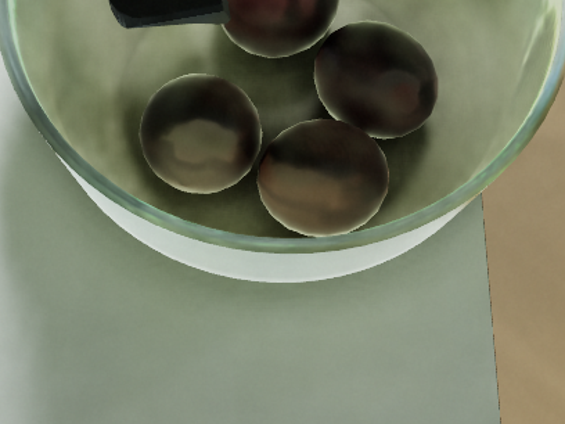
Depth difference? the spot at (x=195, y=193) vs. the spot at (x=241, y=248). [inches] 2.6 inches.
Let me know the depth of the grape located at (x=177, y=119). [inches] 17.9 inches.
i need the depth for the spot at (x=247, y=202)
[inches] 18.7 inches.
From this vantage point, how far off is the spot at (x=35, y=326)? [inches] 18.3 inches.
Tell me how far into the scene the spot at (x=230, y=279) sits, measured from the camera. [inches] 18.5 inches.
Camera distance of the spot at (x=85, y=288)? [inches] 18.5 inches.
